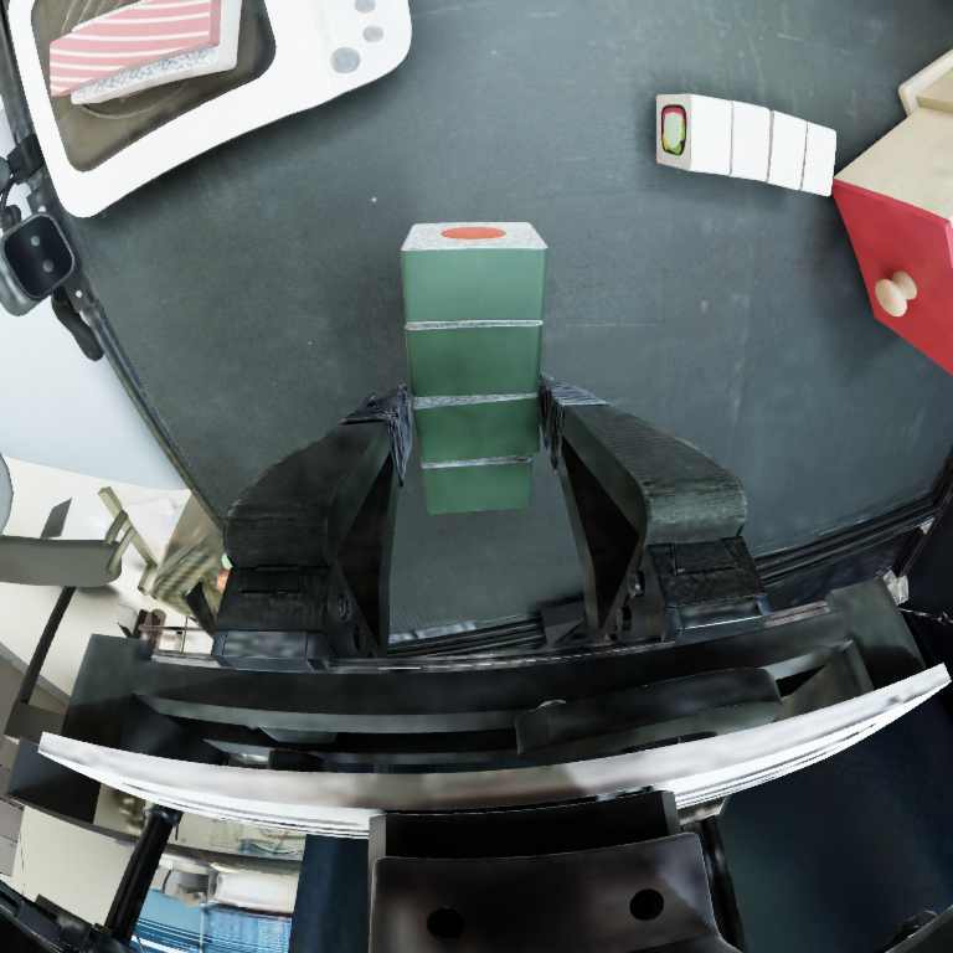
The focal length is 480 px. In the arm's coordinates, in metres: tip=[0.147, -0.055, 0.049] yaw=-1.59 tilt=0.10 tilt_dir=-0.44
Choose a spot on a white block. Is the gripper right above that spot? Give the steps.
White block: at (680, 134)
Where the gripper would land: (468, 353)
Error right in the picture ≈ 0.101 m
Error up in the picture ≈ 0.083 m
Picture right, in the arm's axes = (cos(yaw), sin(yaw)) = (cos(-1.59), sin(-1.59)) = (-0.019, -1.000)
Picture up, in the arm's axes = (-sin(yaw), cos(yaw)) = (1.000, -0.019)
Move = error right * picture right + error up * picture up = 0.101 * (-0.019, -1.000) + 0.083 * (1.000, -0.019) = (0.081, -0.103) m
Target = tip + move = (0.147, -0.055) + (0.081, -0.103) = (0.228, -0.158) m
Distance to move = sqrt(0.081^2 + (-0.103)^2) = 0.131 m
Lined up (within 0.02 m)? 0.131 >= 0.02, so no
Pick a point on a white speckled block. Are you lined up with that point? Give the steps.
White speckled block: at (112, 88)
Where the gripper would land: (468, 353)
Error right in the picture ≈ -0.133 m
Error up in the picture ≈ 0.127 m
Picture right, in the arm's axes = (cos(yaw), sin(yaw)) = (cos(-1.59), sin(-1.59)) = (-0.019, -1.000)
Picture up, in the arm's axes = (-sin(yaw), cos(yaw)) = (1.000, -0.019)
Move = error right * picture right + error up * picture up = -0.133 * (-0.019, -1.000) + 0.127 * (1.000, -0.019) = (0.130, 0.131) m
Target = tip + move = (0.147, -0.055) + (0.130, 0.131) = (0.277, 0.076) m
Distance to move = sqrt(0.130^2 + 0.131^2) = 0.185 m
Lined up (within 0.02 m)? 0.185 >= 0.02, so no
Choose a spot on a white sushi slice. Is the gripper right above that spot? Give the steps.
White sushi slice: at (783, 165)
Where the gripper would land: (468, 353)
Error right in the picture ≈ 0.156 m
Error up in the picture ≈ 0.079 m
Picture right, in the arm's axes = (cos(yaw), sin(yaw)) = (cos(-1.59), sin(-1.59)) = (-0.019, -1.000)
Picture up, in the arm's axes = (-sin(yaw), cos(yaw)) = (1.000, -0.019)
Move = error right * picture right + error up * picture up = 0.156 * (-0.019, -1.000) + 0.079 * (1.000, -0.019) = (0.076, -0.158) m
Target = tip + move = (0.147, -0.055) + (0.076, -0.158) = (0.223, -0.213) m
Distance to move = sqrt(0.076^2 + (-0.158)^2) = 0.175 m
Lined up (within 0.02 m)? 0.175 >= 0.02, so no
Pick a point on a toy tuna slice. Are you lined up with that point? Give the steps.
Toy tuna slice: at (168, 41)
Where the gripper would land: (468, 353)
Error right in the picture ≈ -0.100 m
Error up in the picture ≈ 0.134 m
Picture right, in the arm's axes = (cos(yaw), sin(yaw)) = (cos(-1.59), sin(-1.59)) = (-0.019, -1.000)
Picture up, in the arm's axes = (-sin(yaw), cos(yaw)) = (1.000, -0.019)
Move = error right * picture right + error up * picture up = -0.100 * (-0.019, -1.000) + 0.134 * (1.000, -0.019) = (0.136, 0.097) m
Target = tip + move = (0.147, -0.055) + (0.136, 0.097) = (0.283, 0.042) m
Distance to move = sqrt(0.136^2 + 0.097^2) = 0.167 m
Lined up (within 0.02 m)? 0.167 >= 0.02, so no
